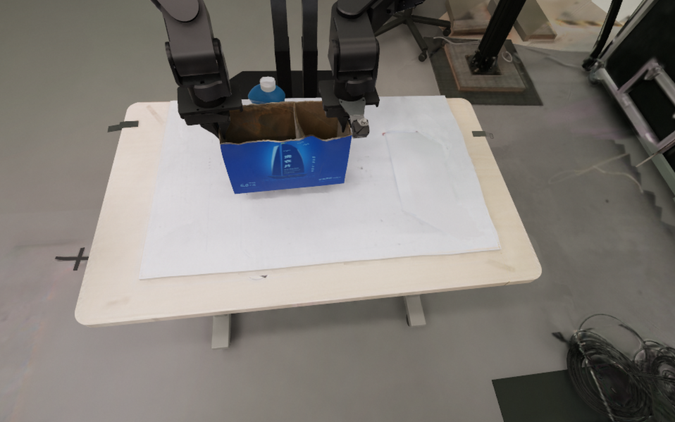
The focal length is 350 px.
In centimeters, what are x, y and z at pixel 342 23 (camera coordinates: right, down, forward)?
(0.8, -29.2, 54.8)

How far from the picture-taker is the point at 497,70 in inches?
82.76

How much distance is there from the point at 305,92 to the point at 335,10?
80.2 centimetres

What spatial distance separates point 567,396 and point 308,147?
4.344 feet

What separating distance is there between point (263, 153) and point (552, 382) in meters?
1.332

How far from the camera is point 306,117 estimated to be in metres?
0.736

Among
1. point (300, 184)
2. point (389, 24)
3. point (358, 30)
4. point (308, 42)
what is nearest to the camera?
point (358, 30)

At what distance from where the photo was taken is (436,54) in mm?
2187

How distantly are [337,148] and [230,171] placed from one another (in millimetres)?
218

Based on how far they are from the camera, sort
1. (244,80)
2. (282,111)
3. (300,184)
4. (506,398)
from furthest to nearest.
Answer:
1. (244,80)
2. (506,398)
3. (300,184)
4. (282,111)

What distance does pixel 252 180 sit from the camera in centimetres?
73.6

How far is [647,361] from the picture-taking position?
1.335 meters

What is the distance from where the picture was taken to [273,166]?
70.4 cm

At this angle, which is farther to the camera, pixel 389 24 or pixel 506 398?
pixel 389 24

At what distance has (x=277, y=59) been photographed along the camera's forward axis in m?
1.205

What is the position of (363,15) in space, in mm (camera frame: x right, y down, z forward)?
(41, -311, 560)

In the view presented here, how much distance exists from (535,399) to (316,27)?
1484 millimetres

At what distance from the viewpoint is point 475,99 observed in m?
2.006

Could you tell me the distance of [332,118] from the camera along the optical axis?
75.0 centimetres

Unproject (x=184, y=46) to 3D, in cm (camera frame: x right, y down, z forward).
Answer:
(-21.6, -23.2, 50.1)

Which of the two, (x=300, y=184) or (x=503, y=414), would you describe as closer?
(x=300, y=184)
